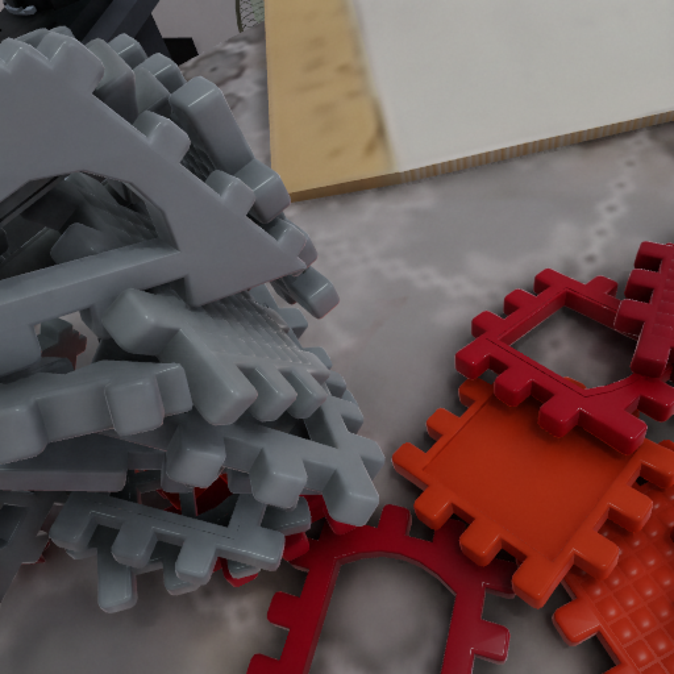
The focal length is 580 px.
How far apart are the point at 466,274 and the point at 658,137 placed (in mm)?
92

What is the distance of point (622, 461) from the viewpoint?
13.6 centimetres

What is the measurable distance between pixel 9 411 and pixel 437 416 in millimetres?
113

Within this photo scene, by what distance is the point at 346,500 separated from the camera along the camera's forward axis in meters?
0.094

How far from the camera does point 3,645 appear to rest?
15.5 cm

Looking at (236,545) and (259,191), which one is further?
(236,545)

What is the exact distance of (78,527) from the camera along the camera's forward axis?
0.123 metres

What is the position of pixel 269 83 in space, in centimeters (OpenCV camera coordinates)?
(-3.2, -12.0, 27.8)

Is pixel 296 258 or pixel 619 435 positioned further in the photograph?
pixel 619 435

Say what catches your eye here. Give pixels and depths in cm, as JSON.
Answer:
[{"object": "red arch panel", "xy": [465, 631], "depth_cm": 12.8}]

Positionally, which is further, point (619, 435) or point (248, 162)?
point (619, 435)

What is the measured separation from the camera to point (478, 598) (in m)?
0.131

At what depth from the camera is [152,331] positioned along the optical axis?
0.077m

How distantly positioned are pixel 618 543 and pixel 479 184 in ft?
0.442

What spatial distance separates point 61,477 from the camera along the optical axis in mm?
111

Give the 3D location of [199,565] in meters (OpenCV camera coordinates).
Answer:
(-0.028, 0.047, 0.120)

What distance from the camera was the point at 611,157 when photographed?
0.211 metres

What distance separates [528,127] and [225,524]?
18.0 cm
